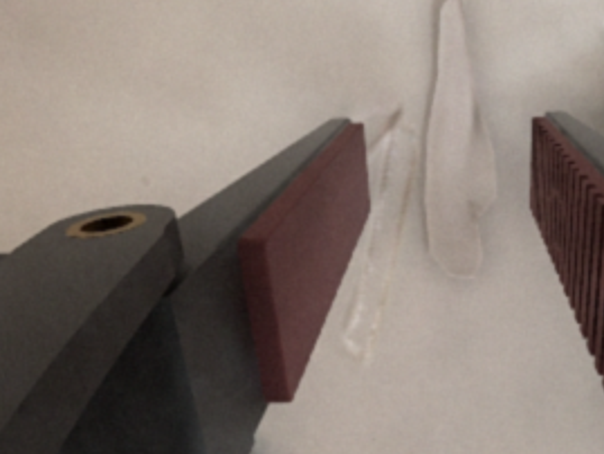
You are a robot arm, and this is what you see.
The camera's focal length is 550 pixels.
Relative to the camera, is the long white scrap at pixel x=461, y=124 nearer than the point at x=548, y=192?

No

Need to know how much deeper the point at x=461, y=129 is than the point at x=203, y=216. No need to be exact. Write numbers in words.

Eight centimetres

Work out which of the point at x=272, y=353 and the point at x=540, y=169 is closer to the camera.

The point at x=272, y=353

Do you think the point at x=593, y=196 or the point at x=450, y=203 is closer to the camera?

The point at x=593, y=196

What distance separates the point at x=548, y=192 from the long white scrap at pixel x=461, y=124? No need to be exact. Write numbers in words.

Five centimetres

